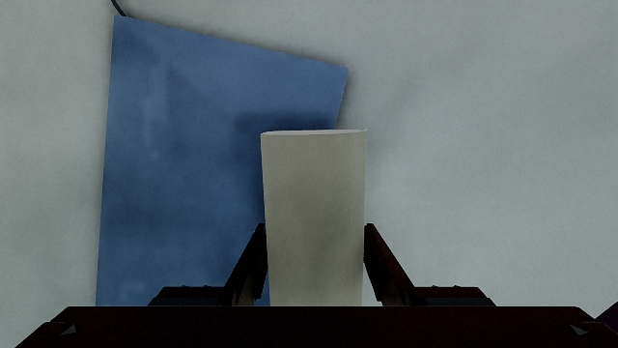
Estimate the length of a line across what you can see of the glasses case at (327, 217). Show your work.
Physical span ≈ 5.2 cm
Edge pixels: (265, 217), (365, 217)
Apparent span = 365 − 265 = 100 px
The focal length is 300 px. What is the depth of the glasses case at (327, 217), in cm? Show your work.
Distance = focal length × physical span ÷ apparent span = 300 × 5.2 ÷ 100 = 15.6 cm
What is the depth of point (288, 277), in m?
0.158
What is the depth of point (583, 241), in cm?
21.7
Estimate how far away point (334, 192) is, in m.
0.147
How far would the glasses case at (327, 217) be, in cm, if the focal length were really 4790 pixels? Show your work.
Distance = focal length × physical span ÷ apparent span = 4790 × 5.2 ÷ 100 = 249.1 cm
